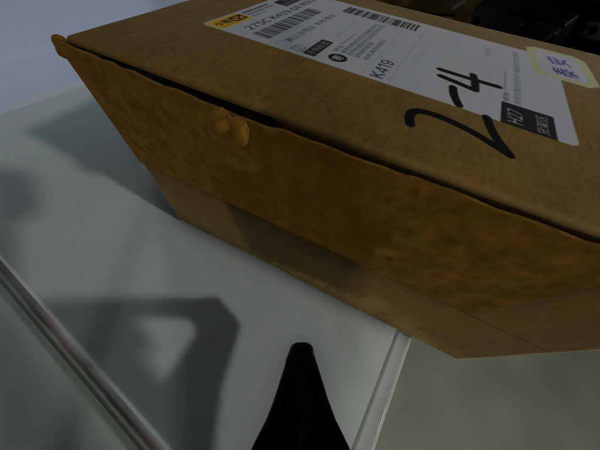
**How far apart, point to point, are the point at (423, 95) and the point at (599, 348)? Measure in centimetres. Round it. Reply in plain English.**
In the real scene, the point at (423, 95) and the point at (599, 348) are separated by 9 centimetres, point to point.

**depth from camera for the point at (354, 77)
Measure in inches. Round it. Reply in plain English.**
The camera sees the point at (354, 77) at a depth of 3 inches.

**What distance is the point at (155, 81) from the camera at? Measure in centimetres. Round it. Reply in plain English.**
The point at (155, 81) has a depth from the camera of 6 centimetres.

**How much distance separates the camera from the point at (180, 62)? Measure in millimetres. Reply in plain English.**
The distance between the lens and the point at (180, 62) is 67 millimetres.

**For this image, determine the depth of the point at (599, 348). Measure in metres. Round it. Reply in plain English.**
Measured from the camera, the point at (599, 348) is 0.07 metres away.

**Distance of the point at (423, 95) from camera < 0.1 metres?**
yes

